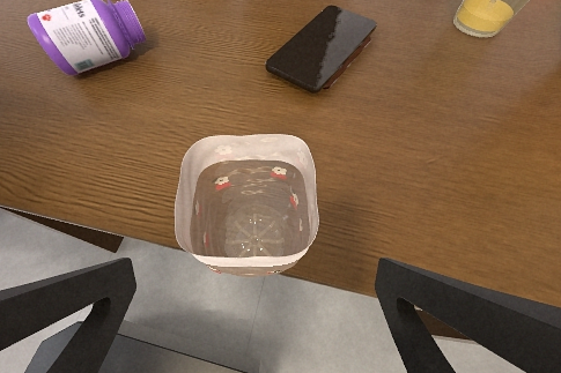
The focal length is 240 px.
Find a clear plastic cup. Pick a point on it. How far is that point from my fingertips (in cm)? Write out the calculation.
Where the fingertips would meet: pixel (255, 274), depth ≈ 9.1 cm
Clear plastic cup: pixel (261, 180), depth ≈ 16.6 cm
Forward = object depth - fingertip depth = 16.6 - 9.1 = 7.5 cm
Right of the fingertips ≈ 0.1 cm
Down from the fingertips ≈ -4.1 cm
Total distance = √(forward² + right² + down²) = √(7.5² + 0.1² + (-4.1)²) = 8.5 cm
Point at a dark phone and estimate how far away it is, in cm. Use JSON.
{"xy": [314, 50], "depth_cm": 28.2}
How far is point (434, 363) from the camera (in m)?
0.07
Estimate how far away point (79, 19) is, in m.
0.24
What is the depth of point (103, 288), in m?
0.07
